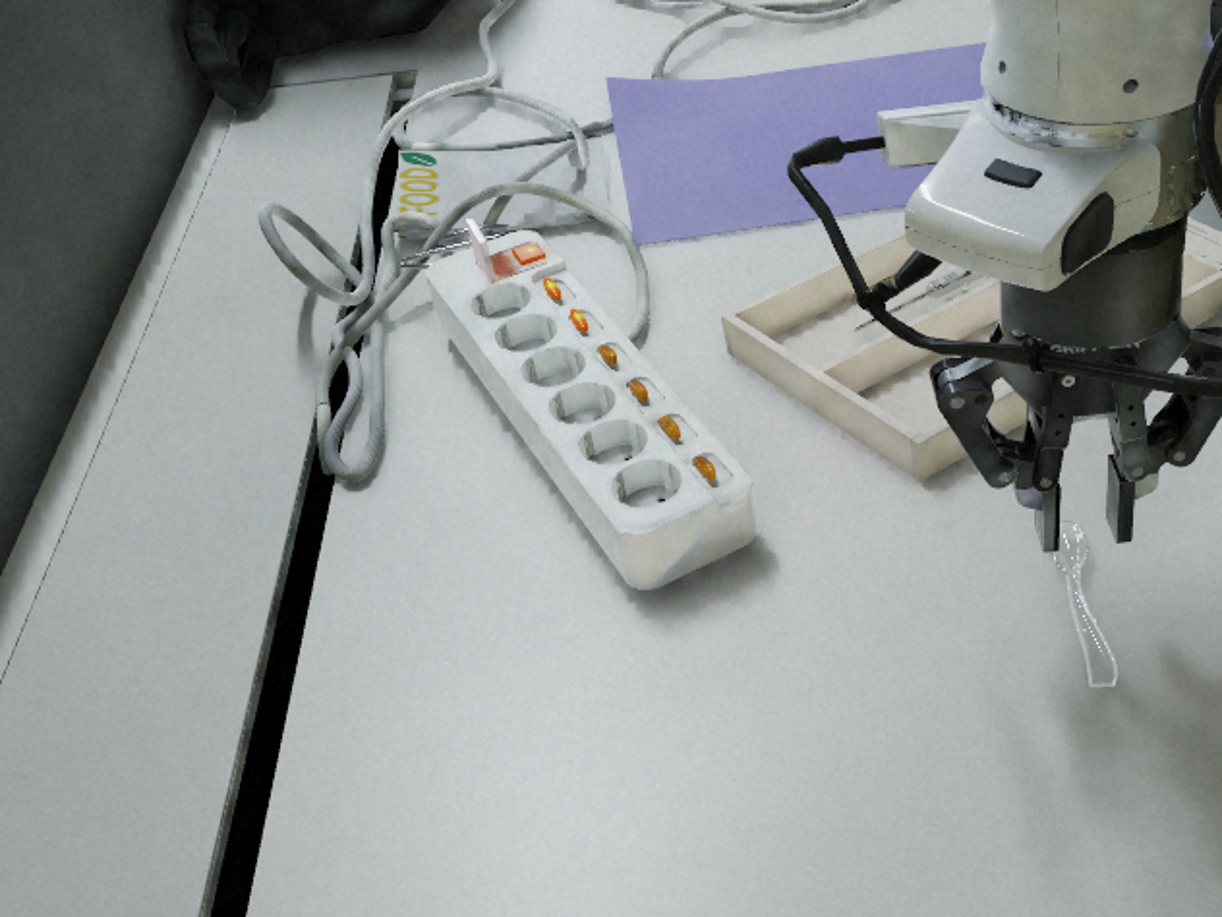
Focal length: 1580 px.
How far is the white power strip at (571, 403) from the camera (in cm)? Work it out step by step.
Actual size ≈ 8.3 cm
Endpoints: (524, 438), (641, 353)
Size in the image = √((641 - 524)² + (438 - 353)²) = 145 px
Distance from the camera = focal length × actual size / size in the image = 1580 × 8.3 / 145 = 90.4 cm
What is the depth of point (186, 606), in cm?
82.5
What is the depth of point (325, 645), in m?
0.796
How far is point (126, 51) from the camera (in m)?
1.161
